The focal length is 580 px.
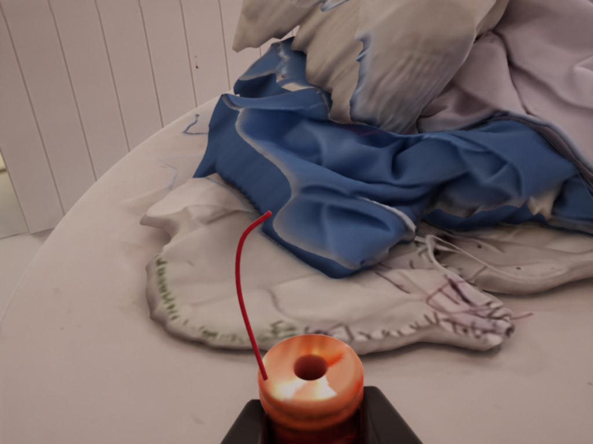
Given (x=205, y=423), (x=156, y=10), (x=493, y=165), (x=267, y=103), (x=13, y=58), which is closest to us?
(x=205, y=423)

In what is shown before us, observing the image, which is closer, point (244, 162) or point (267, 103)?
point (244, 162)

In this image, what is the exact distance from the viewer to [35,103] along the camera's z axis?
4.753 feet

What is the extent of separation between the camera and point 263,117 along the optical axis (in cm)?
28.8

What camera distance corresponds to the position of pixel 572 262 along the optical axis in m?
0.230

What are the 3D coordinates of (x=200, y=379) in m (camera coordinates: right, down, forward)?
(-0.034, 0.055, 0.202)

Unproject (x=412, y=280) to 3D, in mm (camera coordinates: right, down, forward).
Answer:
(44, 22, 218)

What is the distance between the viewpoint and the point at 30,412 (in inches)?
7.62

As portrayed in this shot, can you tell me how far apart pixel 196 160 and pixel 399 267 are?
0.601ft

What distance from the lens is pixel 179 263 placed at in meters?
0.238

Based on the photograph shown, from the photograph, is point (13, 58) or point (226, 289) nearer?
point (226, 289)

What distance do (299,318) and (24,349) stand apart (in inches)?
4.21

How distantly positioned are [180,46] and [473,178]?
4.702 ft

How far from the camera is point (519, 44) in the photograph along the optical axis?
0.997 ft

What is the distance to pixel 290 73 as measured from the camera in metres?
0.328

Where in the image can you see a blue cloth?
(324,198)

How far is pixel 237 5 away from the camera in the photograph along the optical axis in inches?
61.67

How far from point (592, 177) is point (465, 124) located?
6.2 centimetres
